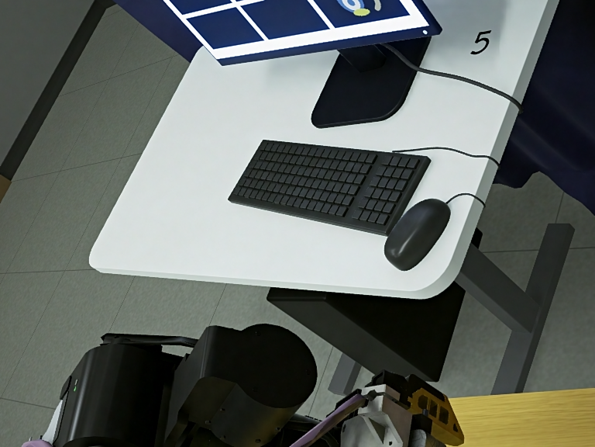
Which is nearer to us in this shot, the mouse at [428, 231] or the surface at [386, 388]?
surface at [386, 388]
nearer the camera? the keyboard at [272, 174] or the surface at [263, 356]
surface at [263, 356]
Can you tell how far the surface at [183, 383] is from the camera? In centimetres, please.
54
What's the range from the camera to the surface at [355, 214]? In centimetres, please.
132
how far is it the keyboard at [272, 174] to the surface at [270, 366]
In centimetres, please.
103
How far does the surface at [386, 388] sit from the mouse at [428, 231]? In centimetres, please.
67
